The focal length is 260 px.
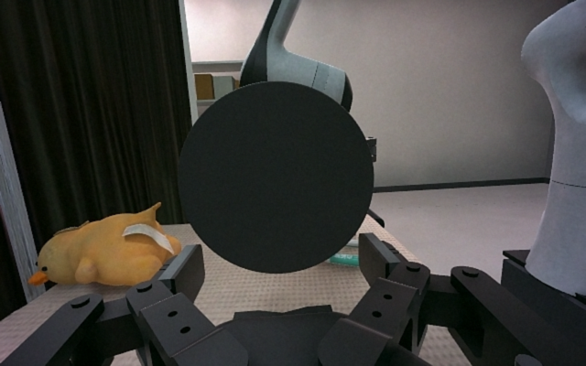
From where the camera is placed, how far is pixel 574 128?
1.104 ft

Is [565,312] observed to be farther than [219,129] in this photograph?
Yes

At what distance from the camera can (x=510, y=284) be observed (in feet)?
1.422

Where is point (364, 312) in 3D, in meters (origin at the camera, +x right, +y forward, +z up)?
(0.019, 0.071, -0.035)

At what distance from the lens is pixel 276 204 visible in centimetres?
11.5

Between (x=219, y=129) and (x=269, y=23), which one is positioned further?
(x=269, y=23)

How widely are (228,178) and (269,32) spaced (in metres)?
0.347

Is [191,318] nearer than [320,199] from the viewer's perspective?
Yes

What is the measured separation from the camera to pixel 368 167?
0.114 meters

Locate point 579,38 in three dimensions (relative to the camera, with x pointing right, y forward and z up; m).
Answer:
(0.355, 0.327, 0.179)

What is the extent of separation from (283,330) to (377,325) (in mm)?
26

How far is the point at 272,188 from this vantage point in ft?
0.372

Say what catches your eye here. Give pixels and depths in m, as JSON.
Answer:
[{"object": "yellow plush toy", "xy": [114, 260], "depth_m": 0.371}]

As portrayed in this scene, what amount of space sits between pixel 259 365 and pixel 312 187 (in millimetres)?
68

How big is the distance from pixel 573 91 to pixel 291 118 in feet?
1.458

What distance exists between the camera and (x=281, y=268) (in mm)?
121

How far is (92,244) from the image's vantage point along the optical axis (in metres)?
0.371

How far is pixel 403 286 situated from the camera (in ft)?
0.267
